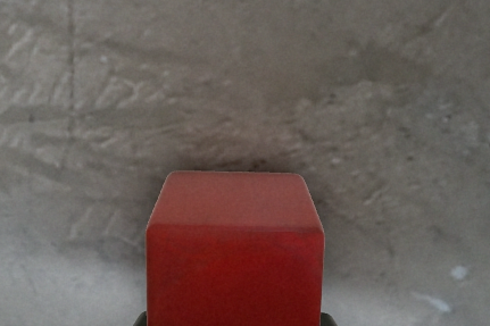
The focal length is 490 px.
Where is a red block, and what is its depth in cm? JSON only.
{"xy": [212, 303], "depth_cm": 8.0}
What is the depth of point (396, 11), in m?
0.099
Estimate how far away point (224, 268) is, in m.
0.079
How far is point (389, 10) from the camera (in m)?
0.099
